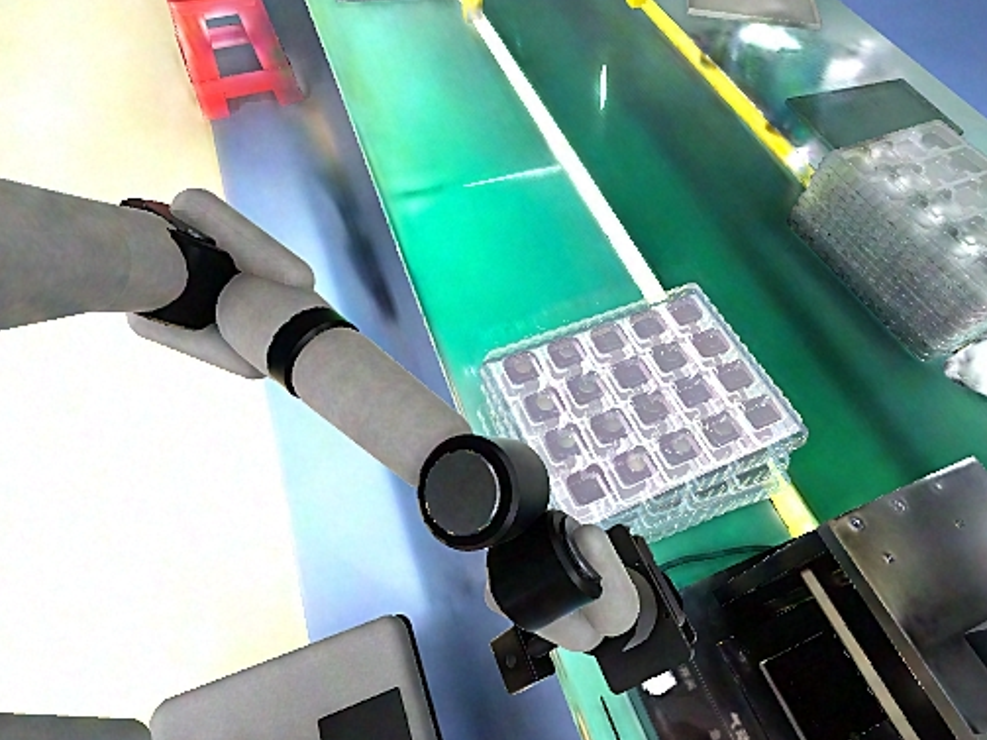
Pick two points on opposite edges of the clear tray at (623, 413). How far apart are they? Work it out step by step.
Real size ≈ 24.6 cm
Edges: (604, 320), (686, 498)
Size in the image = sqrt((686 - 604)^2 + (498 - 320)^2) = 196 px
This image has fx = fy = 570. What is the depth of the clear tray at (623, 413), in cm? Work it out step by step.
Depth = focal length * real size / size in the image = 570 * 24.6 / 196 = 71.5 cm
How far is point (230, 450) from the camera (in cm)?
149.9
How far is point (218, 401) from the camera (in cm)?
157.1
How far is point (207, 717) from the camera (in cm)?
102.0
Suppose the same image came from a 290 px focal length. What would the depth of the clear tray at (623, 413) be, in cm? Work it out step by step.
Depth = focal length * real size / size in the image = 290 * 24.6 / 196 = 36.4 cm
